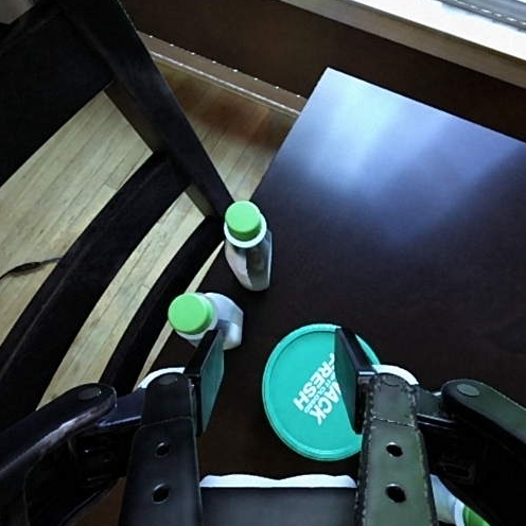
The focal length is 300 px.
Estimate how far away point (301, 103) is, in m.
1.285
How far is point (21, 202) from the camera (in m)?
1.202
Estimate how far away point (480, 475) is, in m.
0.075
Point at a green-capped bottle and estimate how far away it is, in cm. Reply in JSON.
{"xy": [243, 250], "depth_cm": 23.9}
